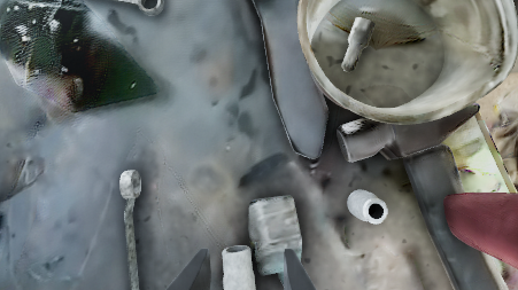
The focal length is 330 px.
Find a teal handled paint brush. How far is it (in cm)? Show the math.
Location: (268, 242)
Edge pixels: (250, 245), (300, 235)
Apparent span = √((300 − 250)² + (245 − 235)²) = 51 px
Actual span ≈ 3.7 cm
Distance = focal length × actual span / apparent span = 330 × 3.7 / 51 = 23.9 cm
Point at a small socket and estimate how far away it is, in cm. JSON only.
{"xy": [362, 198], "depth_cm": 23.0}
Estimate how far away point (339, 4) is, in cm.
22.7
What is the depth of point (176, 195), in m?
0.254
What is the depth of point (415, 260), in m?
0.247
